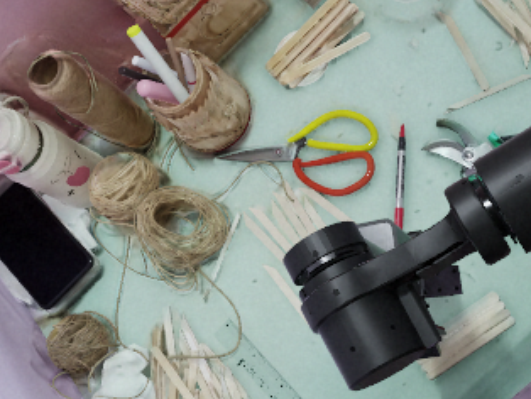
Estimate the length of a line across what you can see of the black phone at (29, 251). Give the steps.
True size: about 9.1 cm
Edge pixels: (9, 270), (63, 221)
Size in pixels = sqrt((63 - 9)^2 + (270 - 221)^2) = 73 px
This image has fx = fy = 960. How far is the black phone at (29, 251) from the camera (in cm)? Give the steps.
Distance = focal length * true size / size in pixels = 960 * 9.1 / 73 = 119.7 cm
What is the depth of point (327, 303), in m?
0.62
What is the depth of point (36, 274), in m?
1.16
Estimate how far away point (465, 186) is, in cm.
62.0
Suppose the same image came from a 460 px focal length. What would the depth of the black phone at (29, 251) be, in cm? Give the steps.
Distance = focal length * true size / size in pixels = 460 * 9.1 / 73 = 57.3 cm
